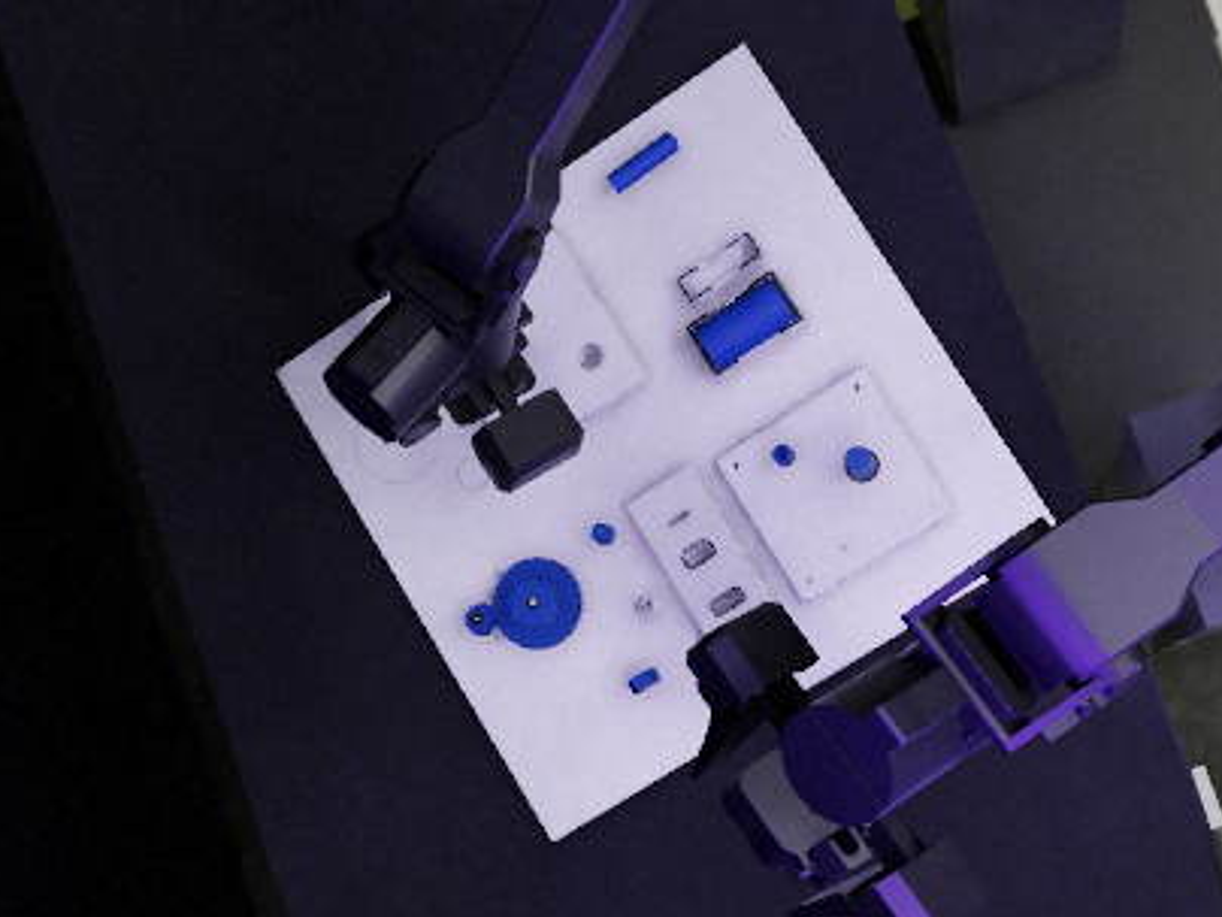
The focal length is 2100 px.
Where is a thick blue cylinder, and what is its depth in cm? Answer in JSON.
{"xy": [772, 310], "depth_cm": 134.4}
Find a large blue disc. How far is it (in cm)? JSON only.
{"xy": [521, 618], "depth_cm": 140.6}
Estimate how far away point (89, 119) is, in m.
1.530
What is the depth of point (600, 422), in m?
1.410
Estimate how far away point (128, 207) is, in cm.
152.1
